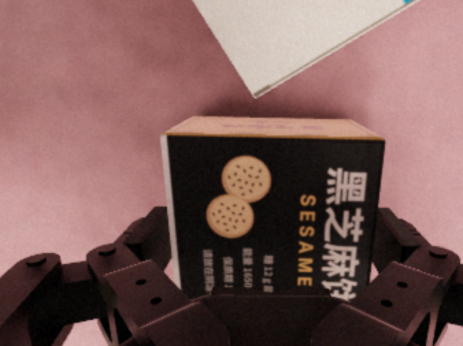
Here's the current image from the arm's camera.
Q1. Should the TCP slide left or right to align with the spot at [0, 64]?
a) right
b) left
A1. b)

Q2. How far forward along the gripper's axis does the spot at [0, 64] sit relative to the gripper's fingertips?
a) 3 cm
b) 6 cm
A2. a)

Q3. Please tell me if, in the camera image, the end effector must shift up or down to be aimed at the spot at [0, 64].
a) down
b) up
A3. b)

